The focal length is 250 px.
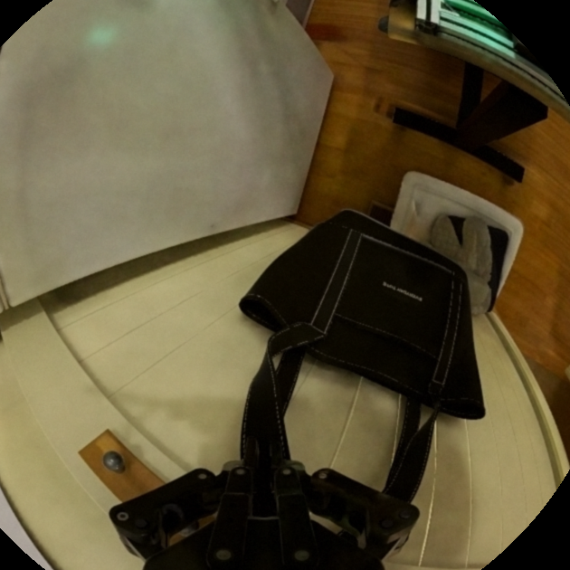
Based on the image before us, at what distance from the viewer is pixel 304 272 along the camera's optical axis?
43.0 centimetres

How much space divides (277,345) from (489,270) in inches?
38.32

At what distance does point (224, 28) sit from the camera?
11.35 inches

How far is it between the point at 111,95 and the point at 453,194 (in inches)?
41.24

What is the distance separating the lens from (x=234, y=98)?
1.432ft

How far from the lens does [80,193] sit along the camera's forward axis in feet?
0.816

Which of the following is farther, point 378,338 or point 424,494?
point 378,338

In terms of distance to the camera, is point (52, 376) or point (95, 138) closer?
point (52, 376)

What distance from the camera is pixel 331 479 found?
0.305 ft

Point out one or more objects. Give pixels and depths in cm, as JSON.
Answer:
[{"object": "fridge door", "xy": [123, 74], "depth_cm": 20.5}, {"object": "black bag", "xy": [368, 280], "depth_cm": 42.2}, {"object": "white plastic bin lid", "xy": [426, 208], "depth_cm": 82.1}]

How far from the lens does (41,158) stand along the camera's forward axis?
0.548ft

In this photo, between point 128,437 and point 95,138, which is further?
point 95,138

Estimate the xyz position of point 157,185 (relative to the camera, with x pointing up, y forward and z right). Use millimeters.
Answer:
(184, 383, -230)

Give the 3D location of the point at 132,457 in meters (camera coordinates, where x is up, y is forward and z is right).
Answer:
(-0.158, 0.152, -0.134)

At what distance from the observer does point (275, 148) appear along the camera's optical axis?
0.702m

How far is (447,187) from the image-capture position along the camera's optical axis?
754 millimetres

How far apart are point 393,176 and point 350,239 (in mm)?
694

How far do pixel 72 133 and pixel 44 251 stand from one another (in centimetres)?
17.0
